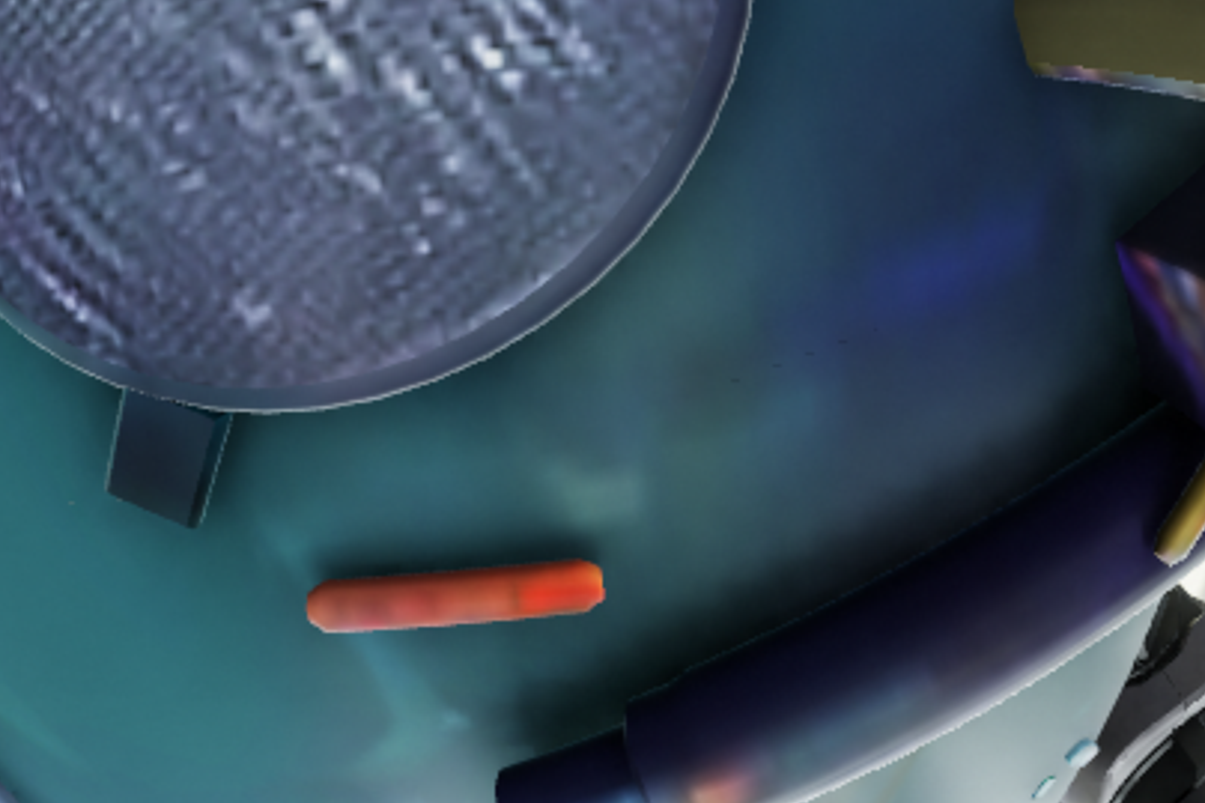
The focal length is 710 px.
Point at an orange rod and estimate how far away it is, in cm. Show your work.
Position in the image: (374, 598)
Edges: (307, 609), (602, 584)
Size in the image = sqrt((602 - 307)^2 + (609 - 584)^2) = 296 px
Actual size ≈ 4.7 cm
Depth = focal length * actual size / size in the image = 710 * 4.7 / 296 = 11.3 cm
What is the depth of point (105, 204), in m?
0.076
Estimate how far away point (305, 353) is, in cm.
8.8
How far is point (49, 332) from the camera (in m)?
0.085
